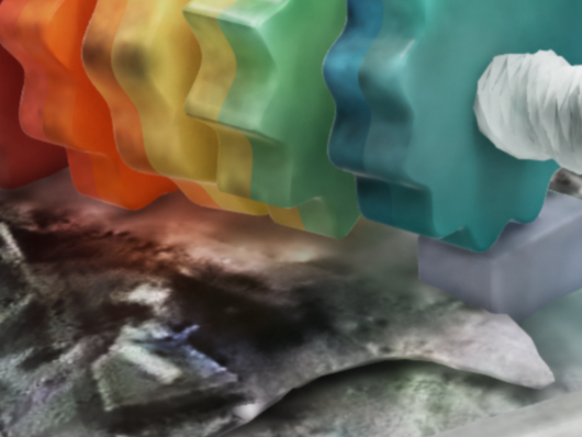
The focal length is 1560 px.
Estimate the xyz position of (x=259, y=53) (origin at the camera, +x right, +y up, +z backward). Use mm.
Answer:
(-9, 46, -438)

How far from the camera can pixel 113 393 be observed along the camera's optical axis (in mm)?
425

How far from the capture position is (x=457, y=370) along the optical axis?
0.443 m

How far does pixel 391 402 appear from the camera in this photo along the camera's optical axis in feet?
1.417

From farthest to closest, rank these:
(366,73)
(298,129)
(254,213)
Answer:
(254,213), (298,129), (366,73)

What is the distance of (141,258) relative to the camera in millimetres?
488

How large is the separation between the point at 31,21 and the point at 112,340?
10.7 cm

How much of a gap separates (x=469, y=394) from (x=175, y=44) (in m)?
0.133

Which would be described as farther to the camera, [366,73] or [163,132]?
[163,132]

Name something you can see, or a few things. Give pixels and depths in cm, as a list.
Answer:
- white ridged rod (537,108): 41.3 cm

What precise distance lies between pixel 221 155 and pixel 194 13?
0.156 feet

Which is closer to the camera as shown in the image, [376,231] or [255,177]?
[255,177]

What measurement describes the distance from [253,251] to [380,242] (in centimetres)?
4.1

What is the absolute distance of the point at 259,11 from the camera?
0.435 metres

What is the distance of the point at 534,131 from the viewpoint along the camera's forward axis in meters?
0.416

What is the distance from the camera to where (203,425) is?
1.353 ft

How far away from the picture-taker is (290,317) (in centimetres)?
45.2

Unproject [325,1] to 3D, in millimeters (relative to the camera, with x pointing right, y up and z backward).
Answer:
(10, 62, -447)
